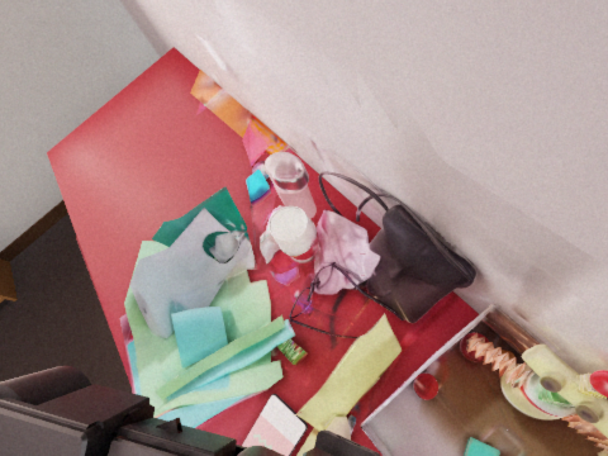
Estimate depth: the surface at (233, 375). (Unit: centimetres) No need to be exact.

It's about 63 centimeters away.

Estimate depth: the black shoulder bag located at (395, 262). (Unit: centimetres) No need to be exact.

It's about 56 centimeters away.

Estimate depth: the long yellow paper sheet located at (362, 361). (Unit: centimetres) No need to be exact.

It's about 57 centimeters away.

